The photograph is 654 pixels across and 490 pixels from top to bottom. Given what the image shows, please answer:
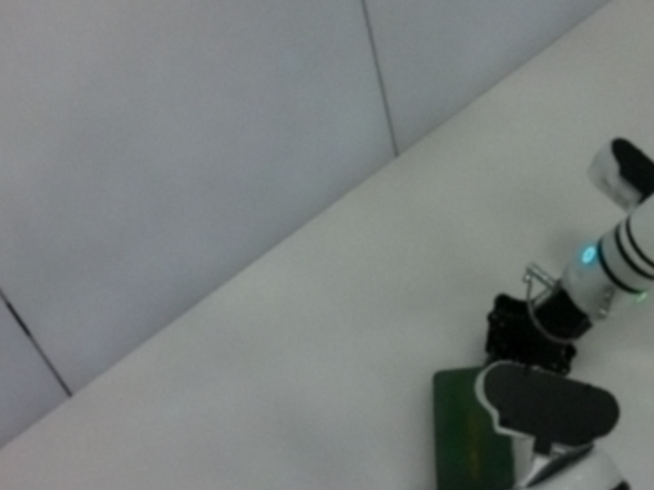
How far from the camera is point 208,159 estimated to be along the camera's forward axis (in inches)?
47.10

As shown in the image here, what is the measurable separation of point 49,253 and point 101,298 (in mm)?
91

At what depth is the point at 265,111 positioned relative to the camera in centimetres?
120.5

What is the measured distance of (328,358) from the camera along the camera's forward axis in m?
1.239

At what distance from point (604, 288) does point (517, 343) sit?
0.124 m

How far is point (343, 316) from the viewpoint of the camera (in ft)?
4.149

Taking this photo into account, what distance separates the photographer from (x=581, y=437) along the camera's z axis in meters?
0.883

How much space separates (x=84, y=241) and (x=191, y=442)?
208 mm

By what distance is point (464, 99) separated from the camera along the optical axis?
1.388 metres

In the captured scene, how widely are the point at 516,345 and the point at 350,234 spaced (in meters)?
0.250

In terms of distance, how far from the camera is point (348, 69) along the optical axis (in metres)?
1.243

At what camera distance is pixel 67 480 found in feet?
3.981

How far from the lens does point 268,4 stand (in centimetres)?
112.8

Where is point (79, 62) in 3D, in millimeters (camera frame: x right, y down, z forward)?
(-190, -141, 1039)

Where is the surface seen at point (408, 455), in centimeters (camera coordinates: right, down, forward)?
(7.2, 18.6, 116.3)

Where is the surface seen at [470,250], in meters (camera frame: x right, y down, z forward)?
(0.140, 0.005, 1.284)
